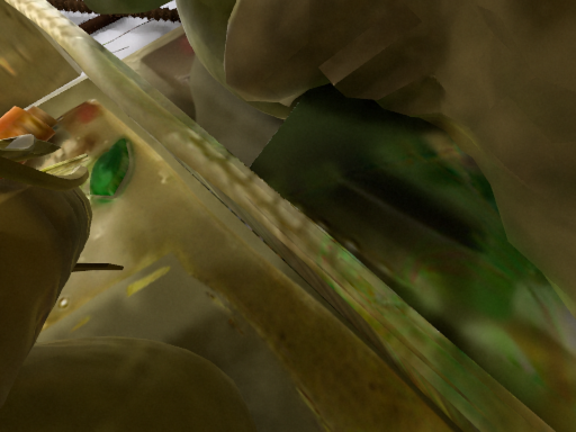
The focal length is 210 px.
- Could you tell me how far apart the green artificial leaf at column 110, row 179 and the surface at column 441, row 186 really are, in meters? No need to be exact.
- 0.17 m
- Could you tell me how far apart the surface at column 498, row 59 and the surface at column 438, row 429 really are, in meters? No need to be exact.
- 0.13 m
- Could you tell me how far apart the surface at column 290, row 428 and the surface at column 331, row 309 really are, in meters? No need to be exact.
- 0.05 m
